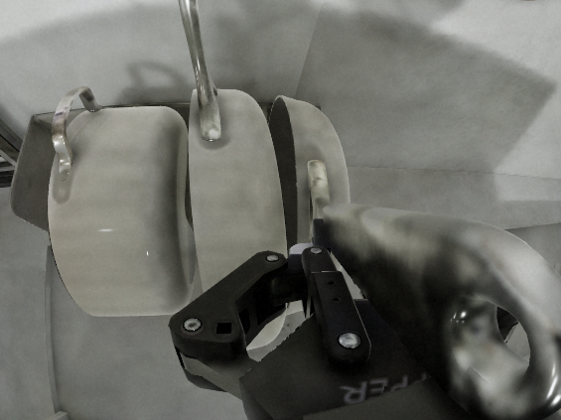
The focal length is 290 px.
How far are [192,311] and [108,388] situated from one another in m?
0.521

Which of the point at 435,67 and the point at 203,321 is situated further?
the point at 435,67

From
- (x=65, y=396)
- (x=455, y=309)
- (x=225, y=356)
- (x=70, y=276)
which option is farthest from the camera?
(x=65, y=396)

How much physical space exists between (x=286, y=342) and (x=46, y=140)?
1.593ft

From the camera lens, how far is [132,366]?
1.407 feet

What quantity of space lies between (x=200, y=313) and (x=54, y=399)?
595 mm

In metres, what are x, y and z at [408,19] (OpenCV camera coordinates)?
(0.130, -0.196, 0.238)

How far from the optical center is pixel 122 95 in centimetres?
32.3

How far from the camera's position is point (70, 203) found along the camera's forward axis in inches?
8.27

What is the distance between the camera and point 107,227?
21.9 centimetres

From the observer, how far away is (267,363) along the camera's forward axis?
2.90 inches

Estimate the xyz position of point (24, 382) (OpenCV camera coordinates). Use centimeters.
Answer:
(-51.0, 34.1, 35.2)

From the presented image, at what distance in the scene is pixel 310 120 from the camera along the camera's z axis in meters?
0.257

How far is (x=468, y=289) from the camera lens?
0.031 meters

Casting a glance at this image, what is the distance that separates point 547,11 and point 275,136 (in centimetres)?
40.9

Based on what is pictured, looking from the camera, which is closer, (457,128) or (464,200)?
(457,128)

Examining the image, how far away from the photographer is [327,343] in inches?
2.83
